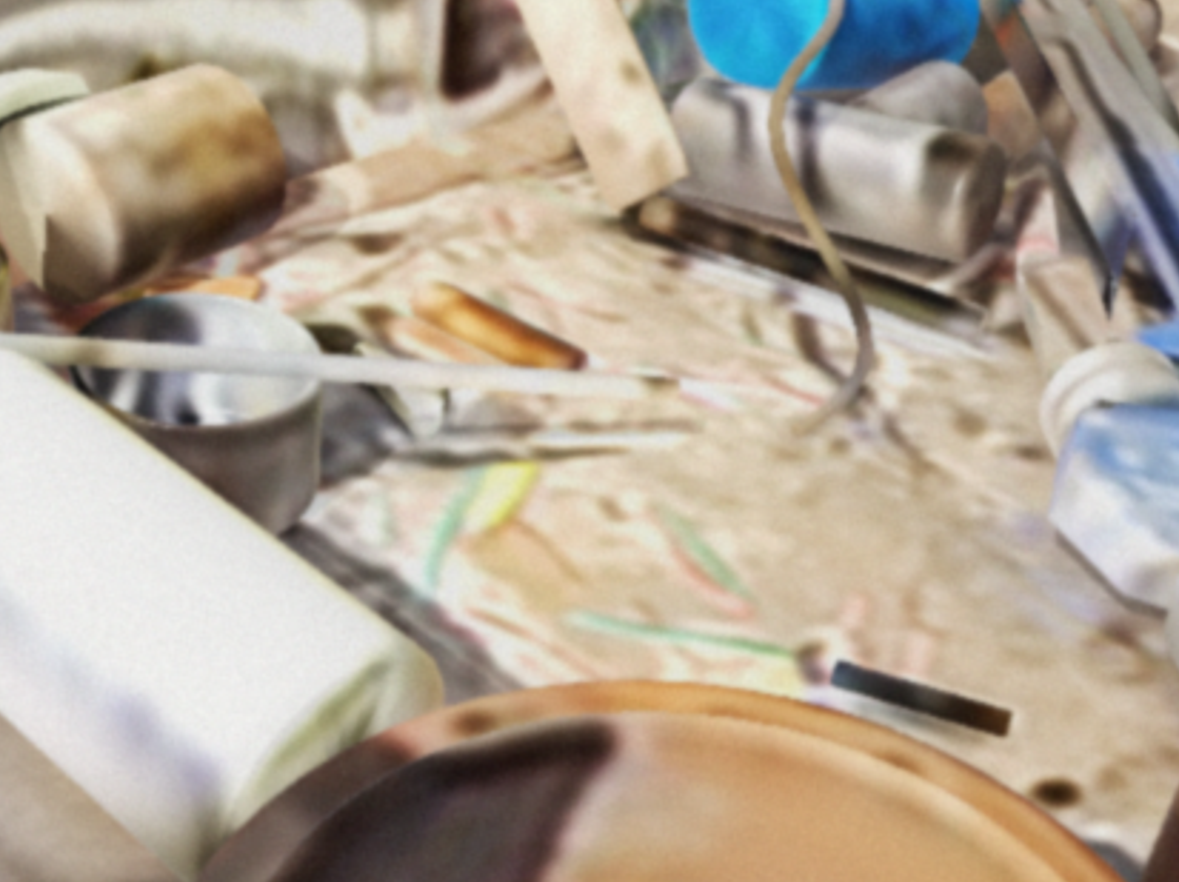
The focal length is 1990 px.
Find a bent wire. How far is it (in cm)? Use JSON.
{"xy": [797, 69], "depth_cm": 51.2}
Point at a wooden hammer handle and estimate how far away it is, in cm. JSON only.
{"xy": [635, 135], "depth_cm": 53.6}
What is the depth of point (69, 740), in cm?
35.5
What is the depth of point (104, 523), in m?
0.36
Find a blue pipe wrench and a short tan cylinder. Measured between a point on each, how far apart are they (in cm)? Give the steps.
Blue pipe wrench: at (1177, 452), depth ≈ 45.5 cm
Short tan cylinder: at (192, 129), depth ≈ 50.7 cm
Difference in the image plane ≈ 24.8 cm
Depth difference = 50.7 - 45.5 = 5.2 cm
Total distance = √(difference in the image plane² + depth difference²) = √(24.8² + 5.2²) = 25.3 cm
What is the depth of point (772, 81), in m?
0.57
